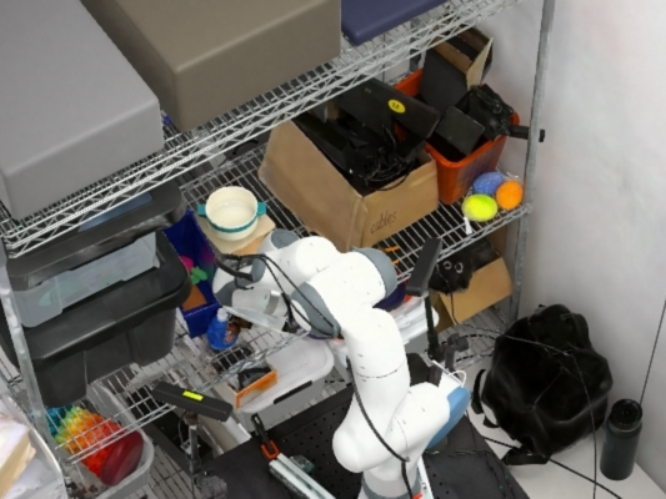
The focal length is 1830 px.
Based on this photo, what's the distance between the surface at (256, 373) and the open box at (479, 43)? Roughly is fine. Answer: 3 feet
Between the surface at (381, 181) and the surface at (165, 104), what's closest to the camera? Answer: the surface at (165, 104)
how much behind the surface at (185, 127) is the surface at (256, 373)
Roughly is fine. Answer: 4 feet
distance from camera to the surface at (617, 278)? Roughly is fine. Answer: 15 feet
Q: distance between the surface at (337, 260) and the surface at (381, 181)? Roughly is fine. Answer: 3 feet
